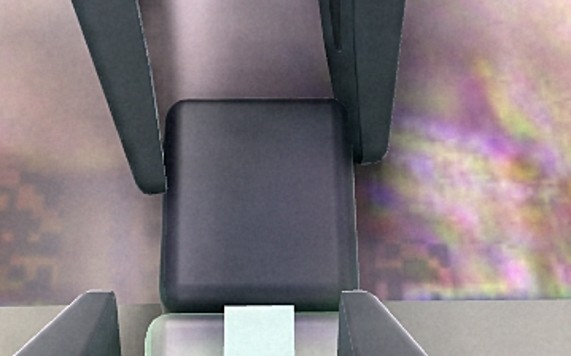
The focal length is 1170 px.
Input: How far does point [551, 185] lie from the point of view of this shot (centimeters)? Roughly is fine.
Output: About 16 centimetres.
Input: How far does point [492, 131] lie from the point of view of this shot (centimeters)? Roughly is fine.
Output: About 16 centimetres.
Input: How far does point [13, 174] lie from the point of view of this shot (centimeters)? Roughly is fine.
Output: About 16 centimetres.
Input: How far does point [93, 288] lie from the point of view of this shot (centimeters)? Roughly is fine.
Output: About 15 centimetres.
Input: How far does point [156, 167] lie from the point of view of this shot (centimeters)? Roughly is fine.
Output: About 14 centimetres.
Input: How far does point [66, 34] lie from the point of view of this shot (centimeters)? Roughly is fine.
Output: About 17 centimetres.
